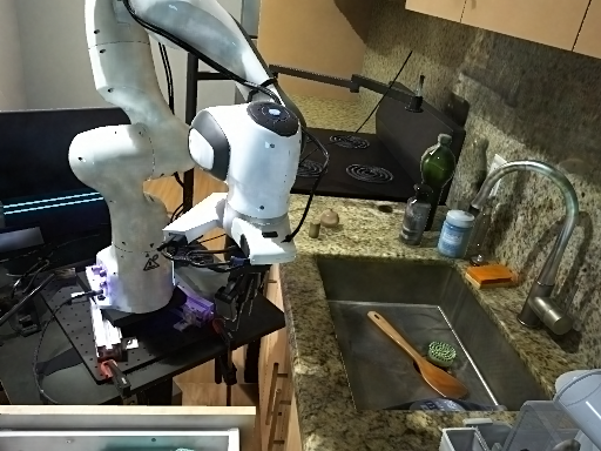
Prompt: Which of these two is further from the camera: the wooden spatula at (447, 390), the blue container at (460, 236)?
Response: The blue container.

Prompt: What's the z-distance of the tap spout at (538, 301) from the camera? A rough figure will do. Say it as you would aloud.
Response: One hundred eight centimetres.

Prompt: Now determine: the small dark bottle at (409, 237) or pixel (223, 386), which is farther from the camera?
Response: Pixel (223, 386).

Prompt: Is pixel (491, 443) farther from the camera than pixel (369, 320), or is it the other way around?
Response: Pixel (369, 320).

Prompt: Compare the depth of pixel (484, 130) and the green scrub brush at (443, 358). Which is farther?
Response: Pixel (484, 130).

